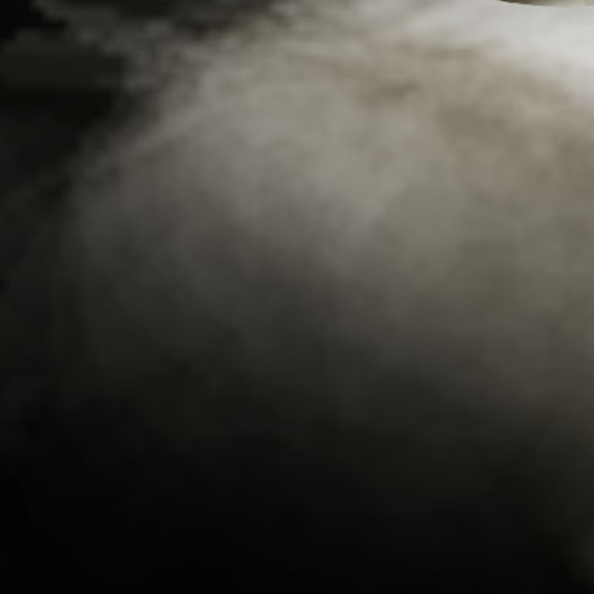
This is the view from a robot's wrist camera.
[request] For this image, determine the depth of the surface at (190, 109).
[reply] 9.3cm
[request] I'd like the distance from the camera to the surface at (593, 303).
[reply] 6.5cm
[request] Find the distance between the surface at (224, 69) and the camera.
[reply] 10.3cm
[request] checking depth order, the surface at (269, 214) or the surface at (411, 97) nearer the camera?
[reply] the surface at (269, 214)
